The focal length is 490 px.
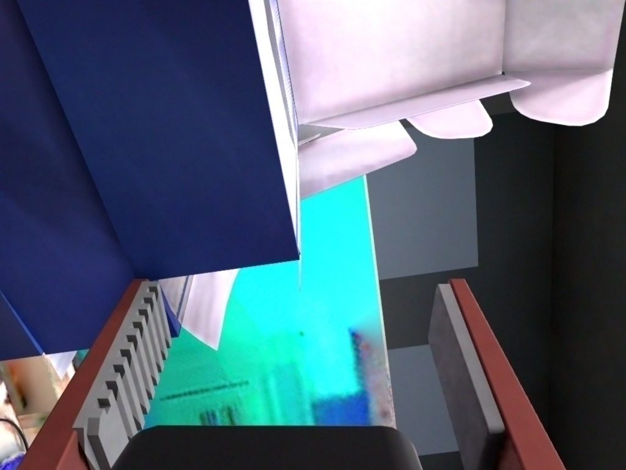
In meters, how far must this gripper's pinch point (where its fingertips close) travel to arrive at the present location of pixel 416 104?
0.116

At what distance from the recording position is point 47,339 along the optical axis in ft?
0.477

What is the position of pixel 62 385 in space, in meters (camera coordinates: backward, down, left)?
(-0.428, 0.132, 0.220)

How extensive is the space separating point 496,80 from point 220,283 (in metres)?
0.147

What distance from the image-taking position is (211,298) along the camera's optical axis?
172 millimetres

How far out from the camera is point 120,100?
0.099m

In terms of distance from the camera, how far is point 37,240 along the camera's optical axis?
0.124 m

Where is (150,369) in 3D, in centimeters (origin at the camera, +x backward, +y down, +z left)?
(-11.1, 3.1, 3.7)

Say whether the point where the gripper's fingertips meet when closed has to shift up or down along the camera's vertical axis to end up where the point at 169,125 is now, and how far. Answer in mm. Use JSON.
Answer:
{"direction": "up", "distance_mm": 42}

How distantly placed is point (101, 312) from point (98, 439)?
0.205 ft

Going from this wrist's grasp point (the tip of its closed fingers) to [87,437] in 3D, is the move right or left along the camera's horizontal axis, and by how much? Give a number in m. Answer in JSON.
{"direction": "left", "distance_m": 0.035}

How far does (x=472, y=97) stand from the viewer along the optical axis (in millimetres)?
191

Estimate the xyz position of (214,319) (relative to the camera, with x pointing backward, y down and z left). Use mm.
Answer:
(-167, 29, 34)

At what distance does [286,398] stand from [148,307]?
38.0cm

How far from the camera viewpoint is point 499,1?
8.30 inches

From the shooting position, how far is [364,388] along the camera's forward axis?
47.0cm

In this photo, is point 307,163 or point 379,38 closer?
point 379,38

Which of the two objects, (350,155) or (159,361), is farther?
(350,155)

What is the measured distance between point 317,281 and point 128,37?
1.159 ft

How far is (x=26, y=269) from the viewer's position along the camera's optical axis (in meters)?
0.130

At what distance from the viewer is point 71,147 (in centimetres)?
11.0

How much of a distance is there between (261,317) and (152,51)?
360 millimetres

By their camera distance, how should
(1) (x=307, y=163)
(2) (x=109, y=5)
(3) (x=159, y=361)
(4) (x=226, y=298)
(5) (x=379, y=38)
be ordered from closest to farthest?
1. (2) (x=109, y=5)
2. (3) (x=159, y=361)
3. (4) (x=226, y=298)
4. (5) (x=379, y=38)
5. (1) (x=307, y=163)

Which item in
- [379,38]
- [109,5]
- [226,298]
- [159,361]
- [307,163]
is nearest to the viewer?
[109,5]

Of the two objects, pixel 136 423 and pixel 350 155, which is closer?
pixel 136 423

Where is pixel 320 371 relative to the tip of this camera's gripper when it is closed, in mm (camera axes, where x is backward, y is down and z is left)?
(-337, 110, -10)

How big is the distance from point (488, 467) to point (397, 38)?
6.71 inches
